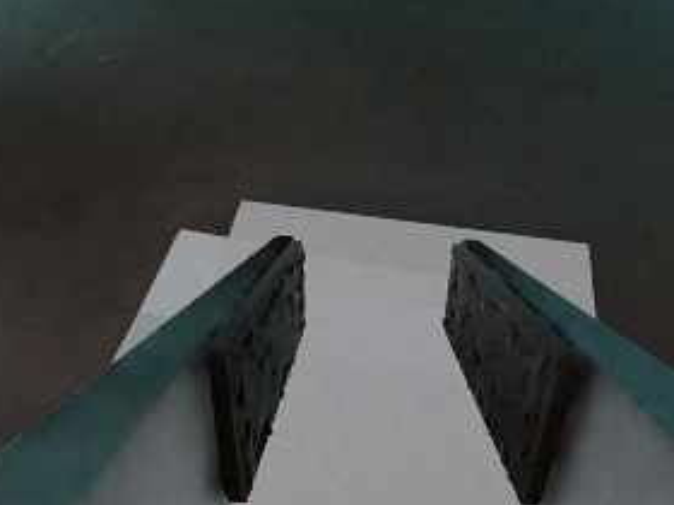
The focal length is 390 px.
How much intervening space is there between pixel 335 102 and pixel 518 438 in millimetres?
194

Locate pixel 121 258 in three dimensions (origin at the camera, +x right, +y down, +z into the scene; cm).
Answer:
(-8.2, 0.5, 16.1)

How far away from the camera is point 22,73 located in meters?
0.233

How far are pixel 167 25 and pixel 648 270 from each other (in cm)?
28.3

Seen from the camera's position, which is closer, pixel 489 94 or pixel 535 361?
pixel 535 361

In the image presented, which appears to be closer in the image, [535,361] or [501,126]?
[535,361]

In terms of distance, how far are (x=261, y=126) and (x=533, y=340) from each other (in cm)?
18.3

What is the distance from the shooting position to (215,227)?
0.168m

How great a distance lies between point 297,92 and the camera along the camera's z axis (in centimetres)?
21.6

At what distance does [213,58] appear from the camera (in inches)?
9.24

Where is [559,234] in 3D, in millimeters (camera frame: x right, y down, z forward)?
(96, -6, 156)

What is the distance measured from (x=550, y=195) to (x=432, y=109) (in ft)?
0.245

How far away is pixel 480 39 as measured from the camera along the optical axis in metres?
0.237

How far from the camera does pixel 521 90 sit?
21.0cm

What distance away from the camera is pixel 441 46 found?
0.768 ft

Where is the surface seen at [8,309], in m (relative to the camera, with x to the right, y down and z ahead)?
(-0.118, 0.024, 0.151)

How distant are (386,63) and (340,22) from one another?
0.047 m

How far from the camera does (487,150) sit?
18.6 cm

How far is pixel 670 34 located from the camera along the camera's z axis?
23.4cm

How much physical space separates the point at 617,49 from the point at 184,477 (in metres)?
0.297
